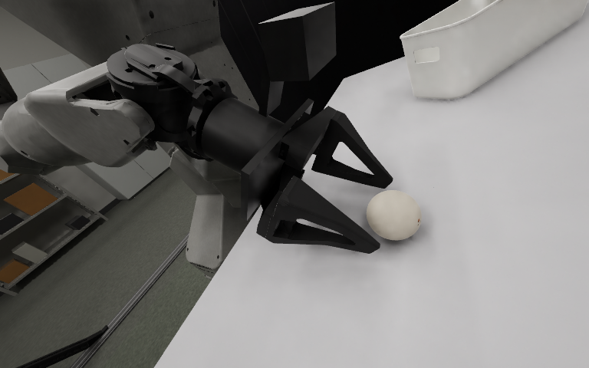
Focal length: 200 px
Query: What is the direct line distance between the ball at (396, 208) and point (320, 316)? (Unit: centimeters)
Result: ~9.7 centimeters
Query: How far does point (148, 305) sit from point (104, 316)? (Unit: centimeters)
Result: ~37.2 centimeters
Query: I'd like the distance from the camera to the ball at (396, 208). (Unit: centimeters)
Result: ~14.5 centimeters
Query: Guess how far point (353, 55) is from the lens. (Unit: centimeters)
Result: ~137.6 centimeters
